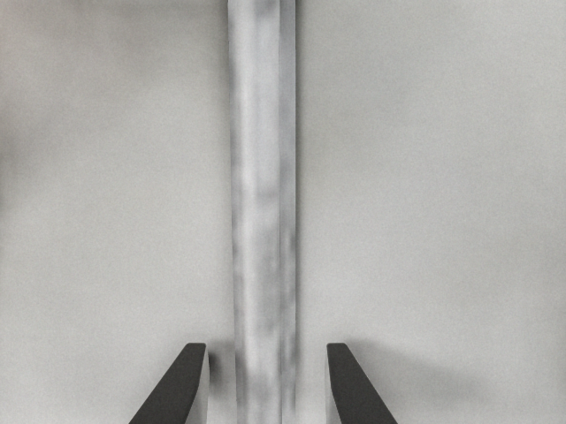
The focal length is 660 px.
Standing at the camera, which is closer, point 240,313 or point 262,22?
point 262,22

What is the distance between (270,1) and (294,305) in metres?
0.06

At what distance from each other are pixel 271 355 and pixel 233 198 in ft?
0.11

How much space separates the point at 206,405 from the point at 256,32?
0.07 m

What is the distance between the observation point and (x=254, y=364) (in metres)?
0.13

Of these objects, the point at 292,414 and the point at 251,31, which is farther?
the point at 292,414

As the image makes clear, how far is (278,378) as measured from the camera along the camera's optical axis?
0.14m

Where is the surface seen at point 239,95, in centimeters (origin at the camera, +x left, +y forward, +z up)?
(0.8, 12.1, 2.1)

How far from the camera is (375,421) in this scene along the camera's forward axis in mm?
112

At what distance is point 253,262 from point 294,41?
0.139 feet

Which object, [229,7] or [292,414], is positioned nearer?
[229,7]

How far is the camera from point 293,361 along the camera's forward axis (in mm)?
139

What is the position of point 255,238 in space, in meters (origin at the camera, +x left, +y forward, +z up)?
(0.005, 0.126, -0.005)

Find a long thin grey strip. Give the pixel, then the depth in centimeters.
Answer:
(249,139), 12.1 centimeters

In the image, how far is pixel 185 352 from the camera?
0.13 m

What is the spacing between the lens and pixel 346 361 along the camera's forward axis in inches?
5.02

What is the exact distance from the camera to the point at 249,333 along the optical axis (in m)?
0.13

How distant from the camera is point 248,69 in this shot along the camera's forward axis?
117 millimetres
